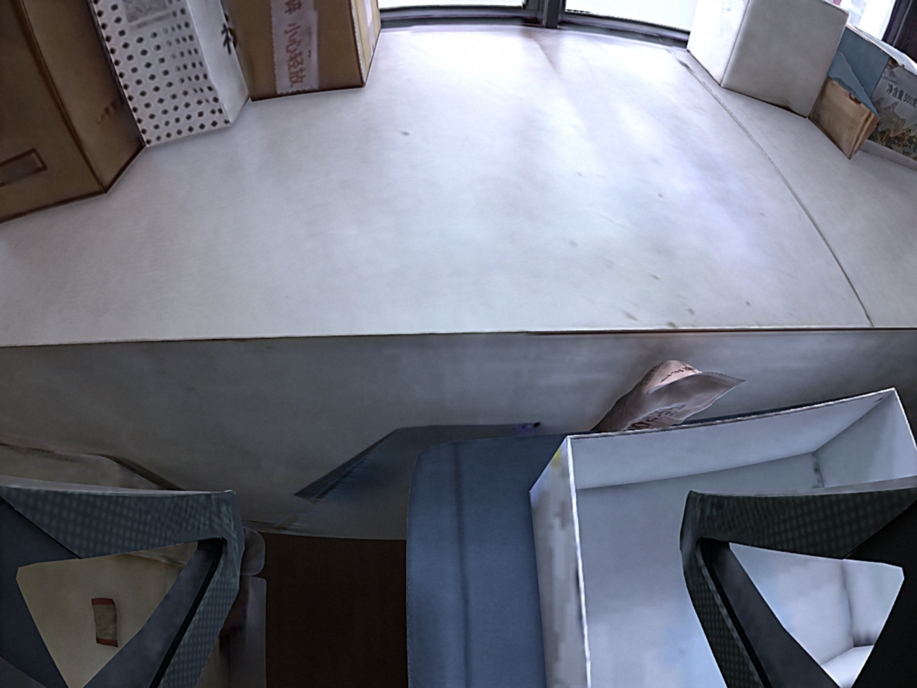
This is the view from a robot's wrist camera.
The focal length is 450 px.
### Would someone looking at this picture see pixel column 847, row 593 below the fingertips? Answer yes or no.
Yes.

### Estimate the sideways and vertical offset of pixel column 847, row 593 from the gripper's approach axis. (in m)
0.347 right, then 0.199 down

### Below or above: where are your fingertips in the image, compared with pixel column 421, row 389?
Below.

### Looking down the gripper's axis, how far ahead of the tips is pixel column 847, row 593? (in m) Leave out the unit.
0.147

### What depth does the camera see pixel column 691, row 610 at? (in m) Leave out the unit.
0.262

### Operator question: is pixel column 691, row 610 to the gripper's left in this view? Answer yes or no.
No.

